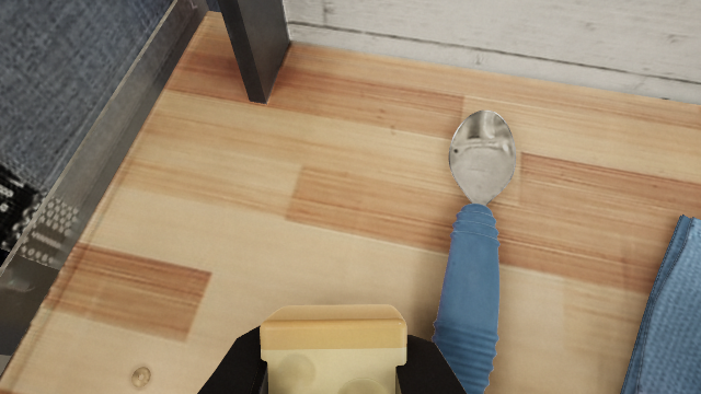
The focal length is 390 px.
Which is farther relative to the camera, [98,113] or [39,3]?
[98,113]

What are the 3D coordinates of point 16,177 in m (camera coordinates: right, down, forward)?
(-0.146, -0.008, 0.170)

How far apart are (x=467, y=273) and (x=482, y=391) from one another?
0.134 feet

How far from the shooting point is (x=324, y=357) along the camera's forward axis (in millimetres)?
96

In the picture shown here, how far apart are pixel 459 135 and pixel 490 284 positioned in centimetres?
7.6

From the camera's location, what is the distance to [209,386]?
0.287 ft

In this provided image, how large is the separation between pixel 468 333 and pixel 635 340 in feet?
0.229

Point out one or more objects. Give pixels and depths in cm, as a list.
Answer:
- spoon (467, 334): 13.7 cm

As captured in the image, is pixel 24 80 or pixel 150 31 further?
pixel 150 31

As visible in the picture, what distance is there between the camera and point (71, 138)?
0.194 m

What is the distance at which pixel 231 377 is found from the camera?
0.091 metres

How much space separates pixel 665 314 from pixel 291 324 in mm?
146

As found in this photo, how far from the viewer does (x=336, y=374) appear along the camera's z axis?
97mm

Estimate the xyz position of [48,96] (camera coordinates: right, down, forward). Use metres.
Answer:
(-0.138, -0.046, 0.177)

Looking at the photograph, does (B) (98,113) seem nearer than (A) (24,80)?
No

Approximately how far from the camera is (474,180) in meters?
0.179

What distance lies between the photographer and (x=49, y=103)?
0.178 m

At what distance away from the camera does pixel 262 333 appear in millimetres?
95
